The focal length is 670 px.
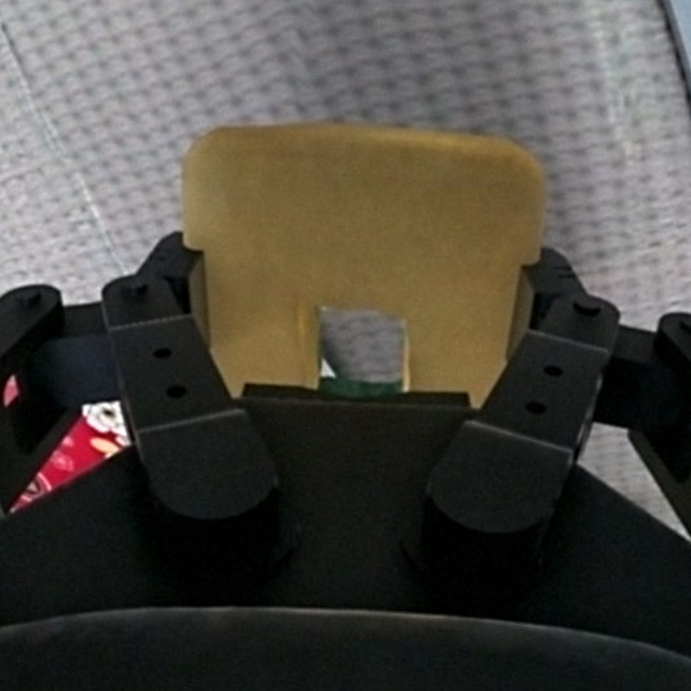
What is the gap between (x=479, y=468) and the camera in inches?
2.55

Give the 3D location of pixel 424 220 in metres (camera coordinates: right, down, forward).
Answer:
(0.015, -0.023, 0.122)

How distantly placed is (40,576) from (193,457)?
2.0 cm

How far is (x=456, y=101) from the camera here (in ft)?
0.72

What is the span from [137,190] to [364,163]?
6.94 inches

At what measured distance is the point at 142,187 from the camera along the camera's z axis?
0.26m

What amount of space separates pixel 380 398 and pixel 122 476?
0.117ft

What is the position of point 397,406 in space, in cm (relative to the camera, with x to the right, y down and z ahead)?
(0.7, 0.8, 8.8)

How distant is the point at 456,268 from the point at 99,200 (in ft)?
0.65

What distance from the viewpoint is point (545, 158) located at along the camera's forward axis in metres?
0.23

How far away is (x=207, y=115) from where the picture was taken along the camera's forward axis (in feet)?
0.78

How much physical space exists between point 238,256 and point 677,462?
3.51 inches

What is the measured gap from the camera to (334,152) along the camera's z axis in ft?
0.38

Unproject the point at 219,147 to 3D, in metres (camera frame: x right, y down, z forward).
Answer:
(-0.023, -0.036, 0.117)

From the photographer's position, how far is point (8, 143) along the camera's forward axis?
0.26 meters

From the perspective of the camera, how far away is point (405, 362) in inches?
6.09

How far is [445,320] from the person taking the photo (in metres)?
0.13
